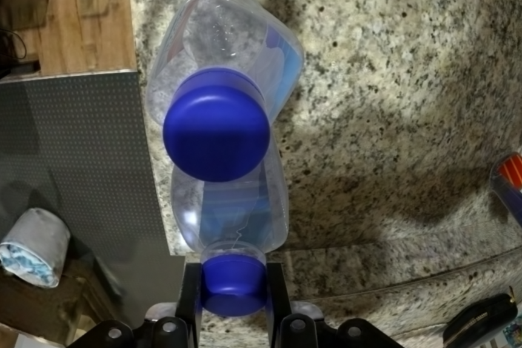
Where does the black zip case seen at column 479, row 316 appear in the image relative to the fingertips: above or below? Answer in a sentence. In the image, the black zip case seen at column 479, row 316 is below the fingertips.
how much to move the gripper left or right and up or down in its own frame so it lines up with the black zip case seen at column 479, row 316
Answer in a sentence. It's 36.1 centimetres right and 22.1 centimetres down in the gripper's frame.
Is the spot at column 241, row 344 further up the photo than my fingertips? No.
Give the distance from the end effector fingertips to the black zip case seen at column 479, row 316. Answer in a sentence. The black zip case seen at column 479, row 316 sits 43.6 centimetres from the gripper's fingertips.
